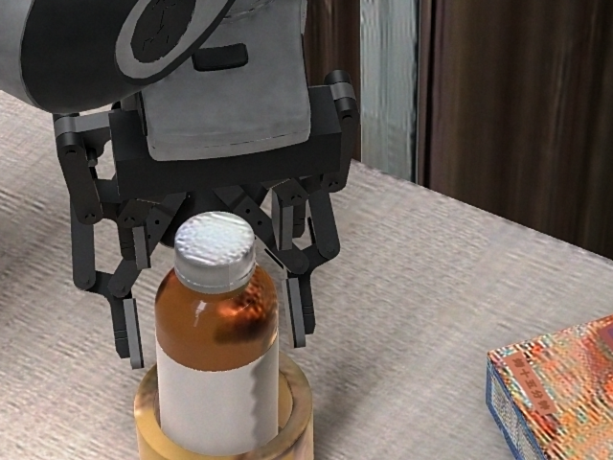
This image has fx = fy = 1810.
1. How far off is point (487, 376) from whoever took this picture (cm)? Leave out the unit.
101.7
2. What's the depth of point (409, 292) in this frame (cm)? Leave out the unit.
109.9
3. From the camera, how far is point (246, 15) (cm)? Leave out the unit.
70.4
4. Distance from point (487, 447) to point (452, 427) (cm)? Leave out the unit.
2.3
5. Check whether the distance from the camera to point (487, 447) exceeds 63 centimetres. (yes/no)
Yes.
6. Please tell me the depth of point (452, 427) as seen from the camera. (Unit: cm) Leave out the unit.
102.3
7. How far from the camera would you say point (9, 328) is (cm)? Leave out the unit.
108.5
